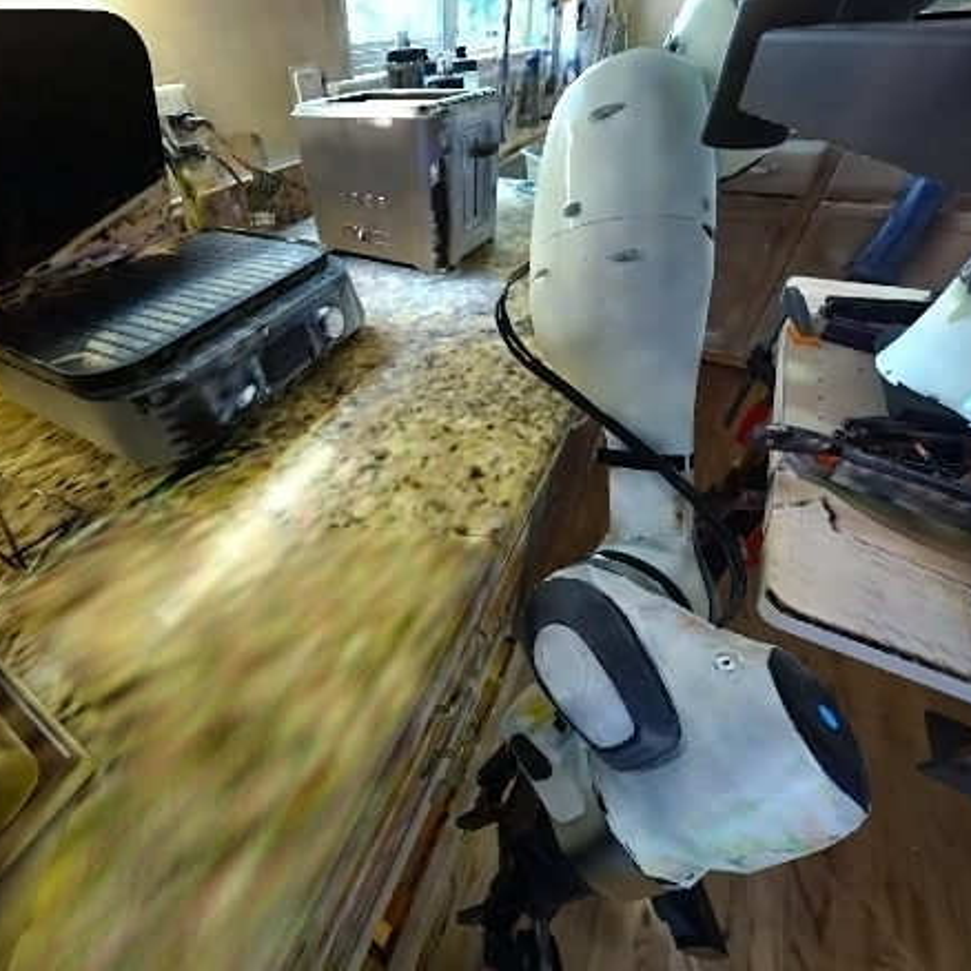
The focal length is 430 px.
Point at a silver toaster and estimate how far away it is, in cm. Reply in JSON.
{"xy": [404, 178], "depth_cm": 54.0}
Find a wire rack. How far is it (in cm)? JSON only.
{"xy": [21, 566], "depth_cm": 29.3}
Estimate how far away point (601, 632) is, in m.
0.252
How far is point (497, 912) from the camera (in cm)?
34.8
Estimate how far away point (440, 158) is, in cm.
51.5
